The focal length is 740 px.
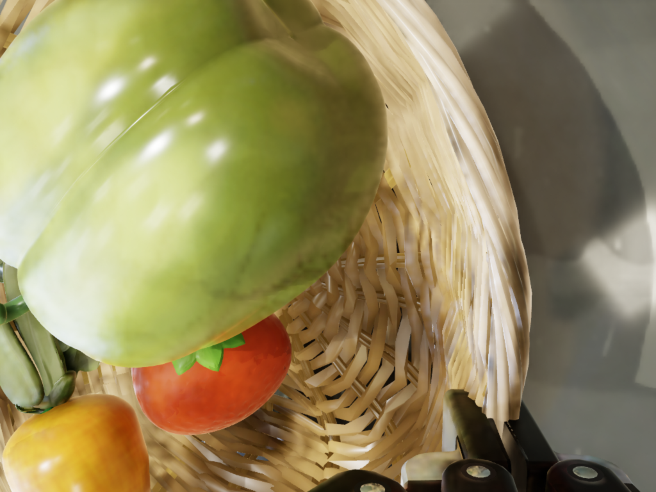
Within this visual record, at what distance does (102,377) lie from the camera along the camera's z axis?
24.7 centimetres

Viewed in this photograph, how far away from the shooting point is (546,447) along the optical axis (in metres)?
0.14

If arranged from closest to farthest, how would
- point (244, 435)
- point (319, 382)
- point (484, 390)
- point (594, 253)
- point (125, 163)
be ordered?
point (125, 163) → point (484, 390) → point (594, 253) → point (319, 382) → point (244, 435)

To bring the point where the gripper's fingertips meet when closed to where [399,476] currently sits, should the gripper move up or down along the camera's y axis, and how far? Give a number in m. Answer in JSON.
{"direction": "down", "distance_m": 0.025}

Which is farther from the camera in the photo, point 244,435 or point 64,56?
point 244,435

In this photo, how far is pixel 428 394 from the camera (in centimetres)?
21.2

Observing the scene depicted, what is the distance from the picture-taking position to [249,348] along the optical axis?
7.73 inches

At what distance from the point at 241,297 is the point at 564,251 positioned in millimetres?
88

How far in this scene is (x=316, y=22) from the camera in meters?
0.15

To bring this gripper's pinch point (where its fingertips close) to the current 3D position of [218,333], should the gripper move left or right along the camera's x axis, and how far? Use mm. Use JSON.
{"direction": "left", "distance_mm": 58}

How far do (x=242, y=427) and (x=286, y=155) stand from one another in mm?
145

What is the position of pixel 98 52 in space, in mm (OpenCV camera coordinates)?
(-40, -34, 128)

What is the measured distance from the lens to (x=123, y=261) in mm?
136

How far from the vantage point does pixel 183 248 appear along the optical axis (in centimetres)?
13.4

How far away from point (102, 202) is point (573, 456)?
3.90 inches

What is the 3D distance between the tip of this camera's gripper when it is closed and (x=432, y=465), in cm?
3.6

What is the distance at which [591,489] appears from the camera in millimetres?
116

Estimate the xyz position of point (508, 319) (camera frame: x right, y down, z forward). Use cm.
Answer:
(3.4, 1.4, 13.7)

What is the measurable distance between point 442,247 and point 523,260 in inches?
2.17

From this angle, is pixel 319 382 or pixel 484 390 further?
pixel 319 382

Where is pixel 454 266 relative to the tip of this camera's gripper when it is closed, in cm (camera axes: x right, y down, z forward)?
(-0.4, -3.7, 0.9)

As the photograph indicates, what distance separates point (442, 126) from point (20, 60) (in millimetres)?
81

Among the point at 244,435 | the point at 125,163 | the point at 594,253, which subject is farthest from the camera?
the point at 244,435

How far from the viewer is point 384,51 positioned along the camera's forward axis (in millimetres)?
158

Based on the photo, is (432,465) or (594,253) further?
(594,253)

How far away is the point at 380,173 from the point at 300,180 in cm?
2.9

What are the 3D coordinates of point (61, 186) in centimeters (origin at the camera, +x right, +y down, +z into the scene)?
(-4.9, -1.1, 13.7)
